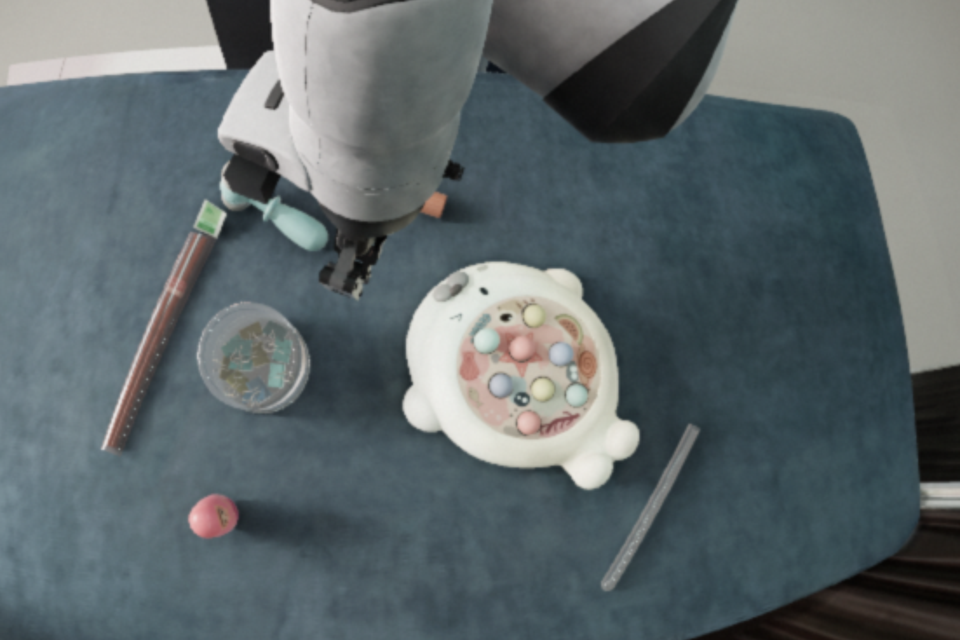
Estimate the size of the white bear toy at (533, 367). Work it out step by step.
True span ~ 21.5 cm
Opposite edges: (407, 333), (618, 390)
Apparent span = sqrt((618 - 407)**2 + (390 - 333)**2) = 219 px
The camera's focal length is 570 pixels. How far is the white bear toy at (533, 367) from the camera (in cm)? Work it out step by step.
Distance from the camera = focal length * true span / apparent span = 570 * 21.5 / 219 = 56.0 cm
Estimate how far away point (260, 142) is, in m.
0.280
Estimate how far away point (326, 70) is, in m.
0.183
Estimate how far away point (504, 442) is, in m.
0.500
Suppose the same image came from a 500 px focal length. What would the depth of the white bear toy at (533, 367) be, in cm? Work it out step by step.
Distance from the camera = focal length * true span / apparent span = 500 * 21.5 / 219 = 49.1 cm
